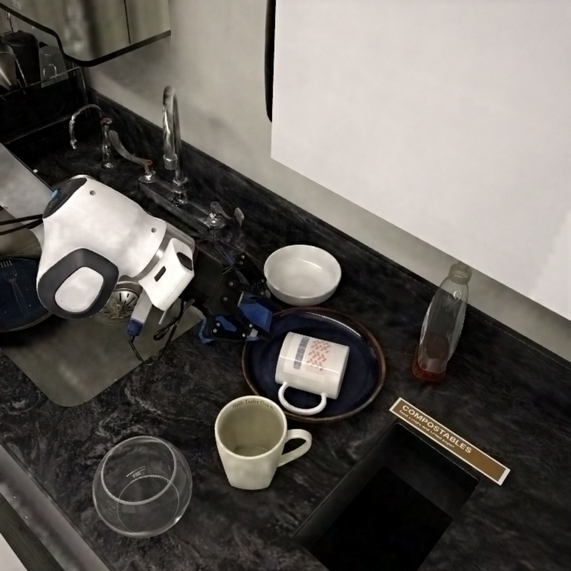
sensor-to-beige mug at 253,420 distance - 792 millimeters
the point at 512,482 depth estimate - 854 millimeters
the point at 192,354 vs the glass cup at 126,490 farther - the point at 192,354
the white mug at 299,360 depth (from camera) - 885 millimeters
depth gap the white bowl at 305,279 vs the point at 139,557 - 360 millimeters
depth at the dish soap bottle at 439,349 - 902 millimeters
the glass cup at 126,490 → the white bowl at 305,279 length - 489 millimeters
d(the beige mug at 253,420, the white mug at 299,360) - 130 millimeters
